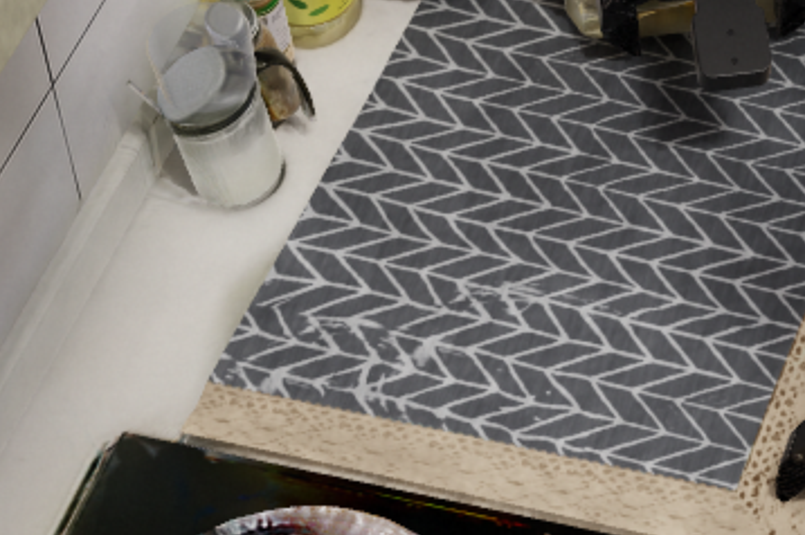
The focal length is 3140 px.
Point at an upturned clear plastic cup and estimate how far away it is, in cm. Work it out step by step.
Pixel: (192, 55)
Edge pixels: (186, 4), (221, 109)
Size in pixels = √((221 - 186)² + (109 - 4)²) = 111 px
True size ≈ 7.9 cm
Depth = focal length × true size / size in pixels = 3140 × 7.9 / 111 = 223.5 cm
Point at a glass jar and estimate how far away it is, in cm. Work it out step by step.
Pixel: (221, 162)
Edge pixels: (180, 148), (260, 96)
Size in pixels = √((260 - 180)² + (148 - 96)²) = 95 px
True size ≈ 6.5 cm
Depth = focal length × true size / size in pixels = 3140 × 6.5 / 95 = 214.8 cm
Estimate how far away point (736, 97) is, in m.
2.215
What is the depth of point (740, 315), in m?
2.060
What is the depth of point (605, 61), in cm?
225.4
